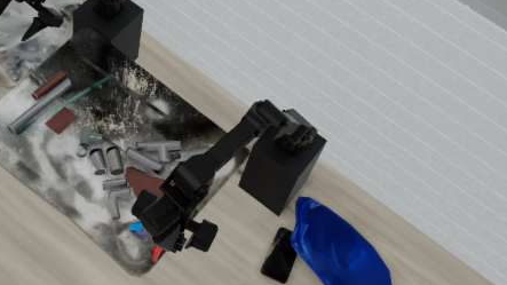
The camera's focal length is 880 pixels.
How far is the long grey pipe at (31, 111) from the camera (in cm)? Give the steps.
Real span ≈ 20.4 cm
Opposite edges: (9, 131), (70, 79)
Span in pixels = √((70 - 9)² + (131 - 79)²) = 80 px
Distance from the camera = focal length · real span / span in pixels = 880 · 20.4 / 80 = 224.4 cm
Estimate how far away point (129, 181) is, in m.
2.17
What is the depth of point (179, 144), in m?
2.22
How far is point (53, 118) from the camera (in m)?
2.24
